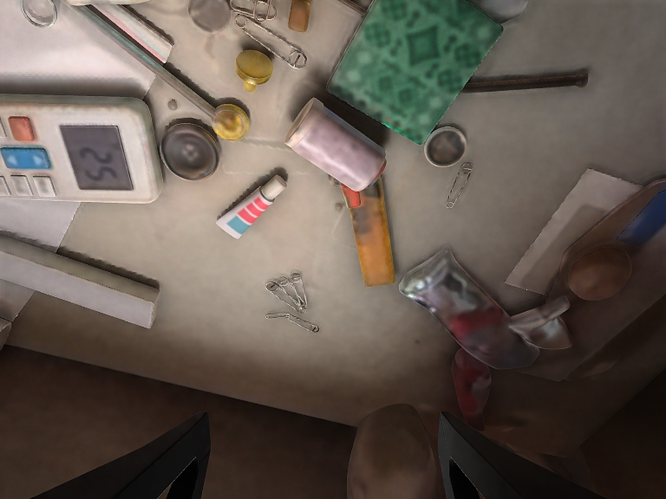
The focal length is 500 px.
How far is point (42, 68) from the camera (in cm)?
24.6
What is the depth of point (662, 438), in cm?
36.1
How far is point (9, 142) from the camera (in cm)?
25.1
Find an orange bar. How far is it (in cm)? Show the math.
Location: (377, 270)
Edges: (354, 235), (388, 229)
Apparent size = sqrt((388 - 354)^2 + (235 - 229)^2) = 35 px
Real size: about 2.0 cm
Distance = focal length * real size / apparent size = 500 * 2.0 / 35 = 28.6 cm
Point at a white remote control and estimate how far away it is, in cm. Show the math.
Location: (86, 158)
Edges: (79, 201), (82, 96)
Apparent size = sqrt((82 - 79)^2 + (201 - 96)^2) = 105 px
Real size: about 5.7 cm
Distance = focal length * real size / apparent size = 500 * 5.7 / 105 = 27.1 cm
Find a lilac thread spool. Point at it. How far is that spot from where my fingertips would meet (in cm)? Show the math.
Where the fingertips would meet: at (324, 429), depth: about 15.8 cm
Lilac thread spool: at (333, 132), depth: about 23.9 cm
Ahead = object depth - fingertip depth = 23.9 - 15.8 = 8.1 cm
Right of the fingertips: about 0.3 cm
Down from the fingertips: about -11.4 cm
Straight-line distance = sqrt(ahead^2 + right^2 + down^2) = sqrt(8.1^2 + 0.3^2 + (-11.4)^2) = 14.0 cm
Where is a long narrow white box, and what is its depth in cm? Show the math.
Location: (95, 294)
Edges: (69, 301), (82, 263)
Apparent size = sqrt((82 - 69)^2 + (301 - 263)^2) = 40 px
Real size: about 2.7 cm
Distance = focal length * real size / apparent size = 500 * 2.7 / 40 = 33.8 cm
